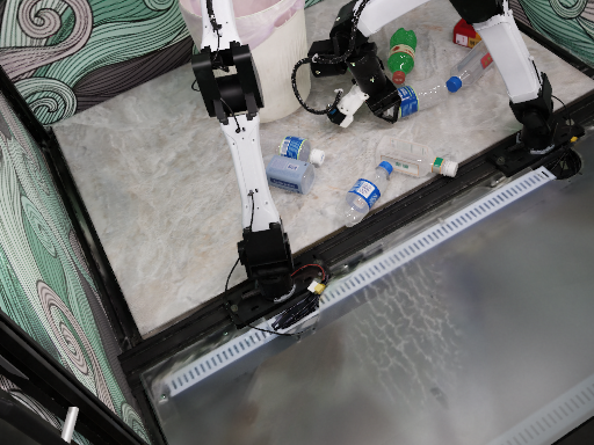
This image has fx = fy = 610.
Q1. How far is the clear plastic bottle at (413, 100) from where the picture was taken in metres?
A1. 1.32 meters

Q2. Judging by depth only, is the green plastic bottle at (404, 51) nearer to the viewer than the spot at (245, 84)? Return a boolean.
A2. false

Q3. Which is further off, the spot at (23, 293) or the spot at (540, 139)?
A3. the spot at (540, 139)

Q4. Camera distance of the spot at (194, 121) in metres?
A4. 1.47 meters

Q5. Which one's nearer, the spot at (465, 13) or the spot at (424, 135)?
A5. the spot at (465, 13)

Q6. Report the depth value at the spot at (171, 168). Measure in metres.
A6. 1.39 meters

